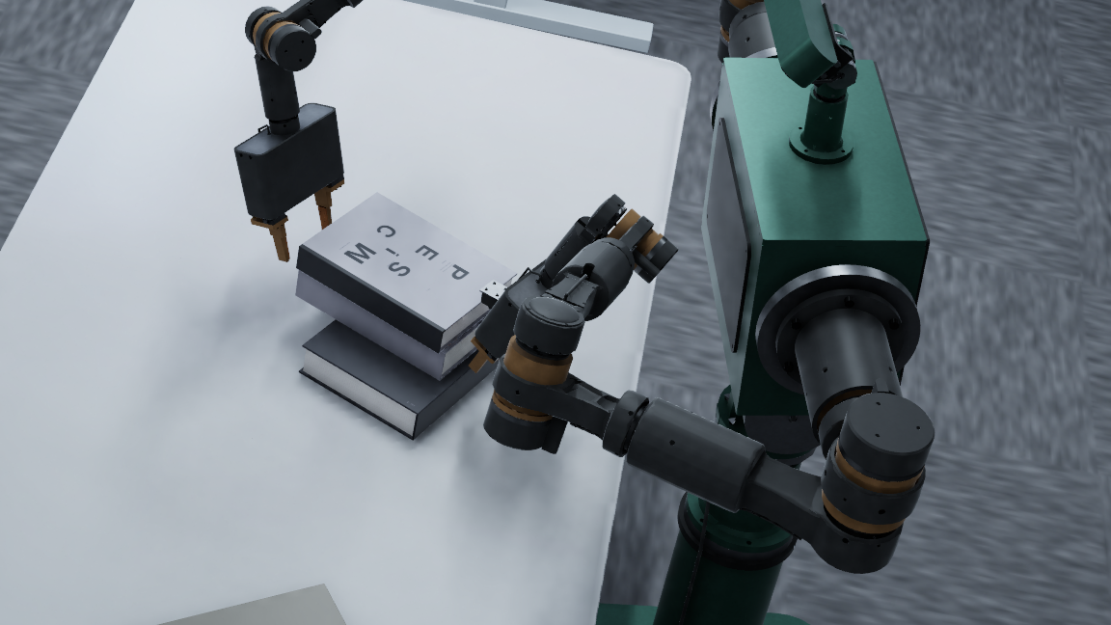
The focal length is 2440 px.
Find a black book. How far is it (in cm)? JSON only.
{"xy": [386, 388], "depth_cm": 285.5}
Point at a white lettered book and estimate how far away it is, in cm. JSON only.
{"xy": [429, 300], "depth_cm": 287.0}
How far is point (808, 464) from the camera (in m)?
4.012
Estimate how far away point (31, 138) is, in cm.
431.5
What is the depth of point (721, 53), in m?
2.950
